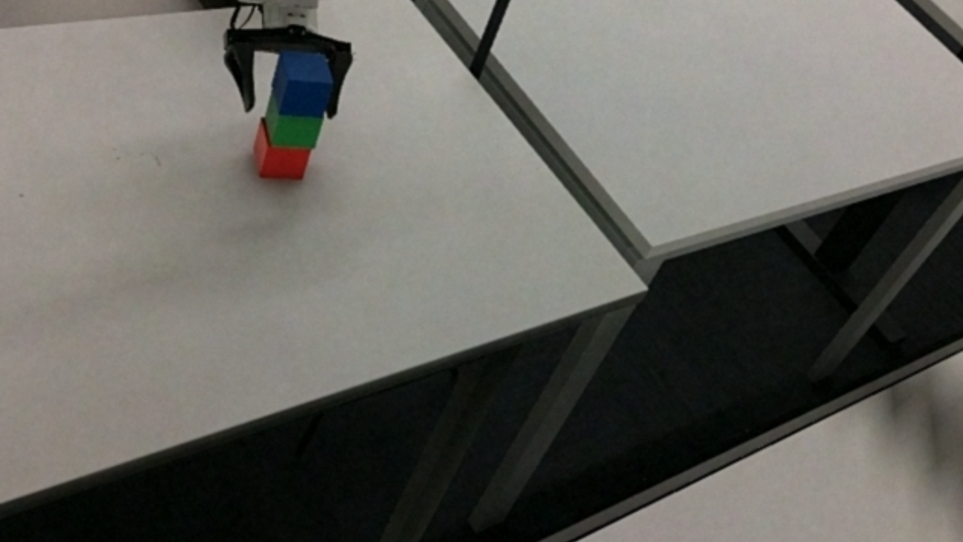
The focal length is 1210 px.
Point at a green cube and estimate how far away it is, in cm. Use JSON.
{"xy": [296, 138], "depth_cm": 136.3}
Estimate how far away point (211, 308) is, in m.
1.24
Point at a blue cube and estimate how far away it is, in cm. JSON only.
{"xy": [302, 77], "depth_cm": 130.3}
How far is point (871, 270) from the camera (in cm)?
301.3
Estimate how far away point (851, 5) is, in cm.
228.0
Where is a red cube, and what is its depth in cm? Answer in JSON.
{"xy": [274, 161], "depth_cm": 137.8}
